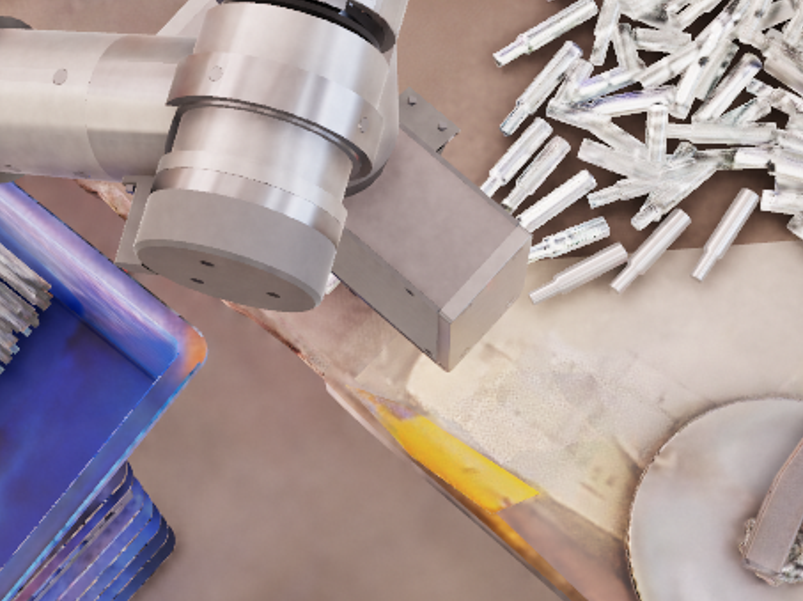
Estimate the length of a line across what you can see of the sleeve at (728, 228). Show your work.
Real span ≈ 4.6 cm
Endpoints: (695, 280), (752, 191)
Span in the image = √((752 − 695)² + (280 − 191)²) = 106 px
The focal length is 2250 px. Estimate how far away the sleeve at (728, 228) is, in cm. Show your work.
Distance = focal length × real span / span in the image = 2250 × 4.6 / 106 = 97.6 cm
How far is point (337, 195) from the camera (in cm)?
63.8
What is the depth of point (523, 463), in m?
0.95
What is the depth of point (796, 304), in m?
0.95
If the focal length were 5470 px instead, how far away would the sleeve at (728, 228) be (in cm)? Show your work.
Distance = focal length × real span / span in the image = 5470 × 4.6 / 106 = 237.4 cm
